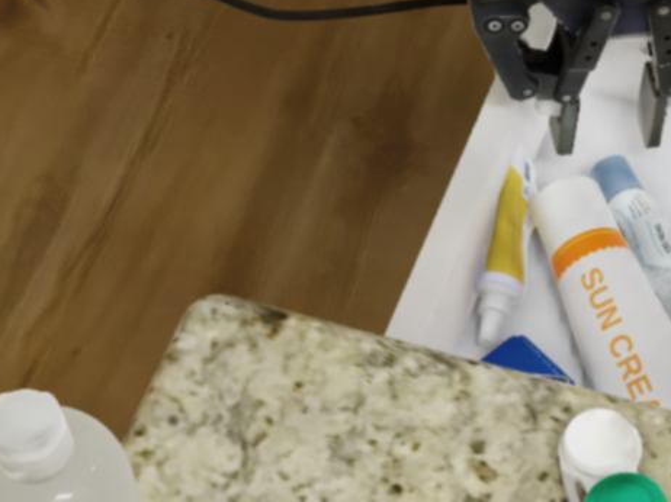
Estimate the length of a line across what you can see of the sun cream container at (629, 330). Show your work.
True size ≈ 4.1 cm
Opposite edges: (582, 357), (665, 311)
Size in pixels = √((665 - 582)² + (357 - 311)²) = 95 px
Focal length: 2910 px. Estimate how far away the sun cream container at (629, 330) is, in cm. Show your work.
Distance = focal length · true size / size in pixels = 2910 · 4.1 / 95 = 125.6 cm
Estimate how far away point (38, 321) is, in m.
2.193
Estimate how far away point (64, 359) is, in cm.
217.1
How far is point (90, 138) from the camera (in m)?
2.291
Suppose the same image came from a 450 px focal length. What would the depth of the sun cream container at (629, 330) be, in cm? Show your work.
Distance = focal length · true size / size in pixels = 450 · 4.1 / 95 = 19.4 cm
